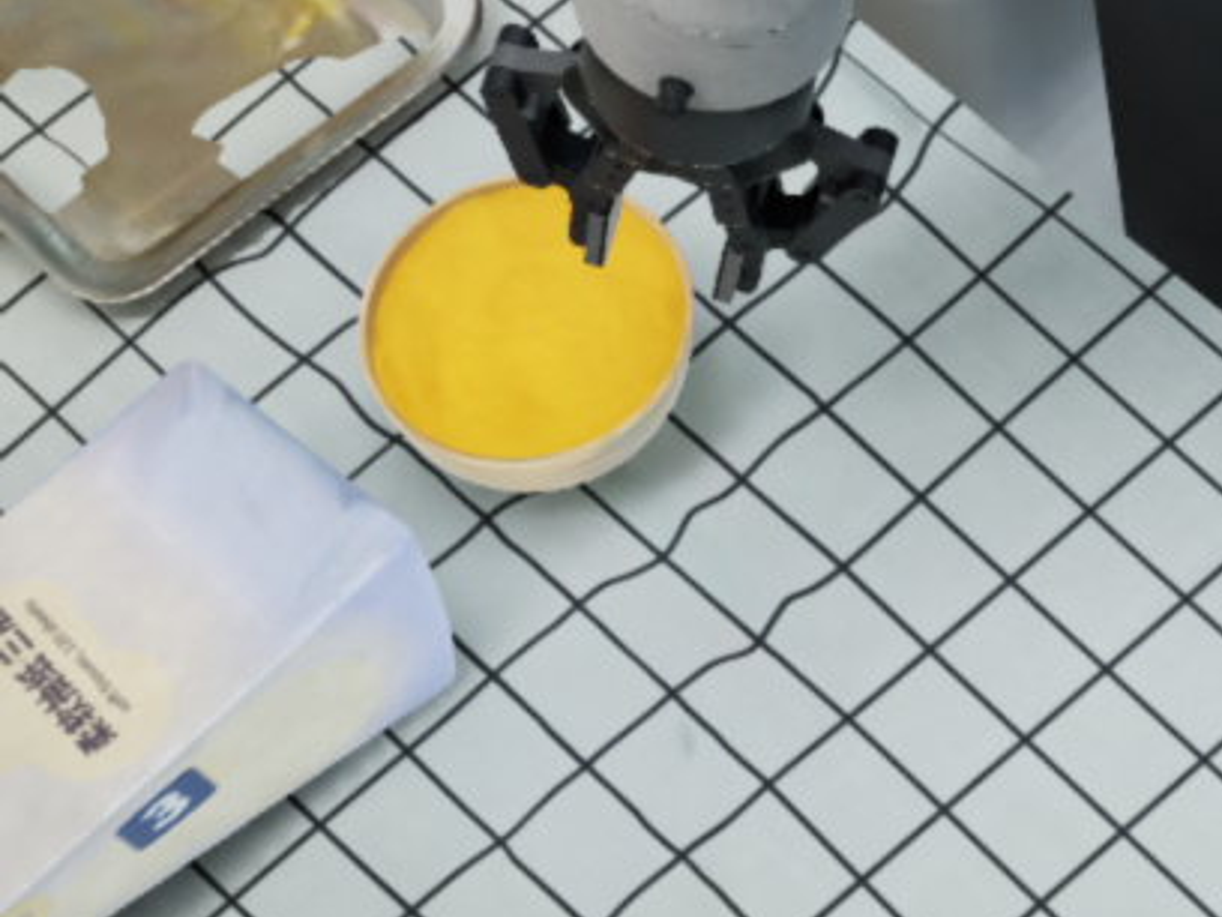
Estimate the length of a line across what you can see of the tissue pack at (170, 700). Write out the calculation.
True size ≈ 13.3 cm
Edge pixels: (29, 492), (251, 818)
Size in pixels = √((251 - 29)² + (818 - 492)²) = 394 px
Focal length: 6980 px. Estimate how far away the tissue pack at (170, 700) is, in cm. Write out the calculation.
Depth = focal length · true size / size in pixels = 6980 · 13.3 / 394 = 235.6 cm
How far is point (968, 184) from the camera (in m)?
2.468
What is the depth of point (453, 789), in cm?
236.2
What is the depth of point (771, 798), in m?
2.349
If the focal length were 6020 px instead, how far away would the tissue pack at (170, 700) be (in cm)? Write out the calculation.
Depth = focal length · true size / size in pixels = 6020 · 13.3 / 394 = 203.2 cm
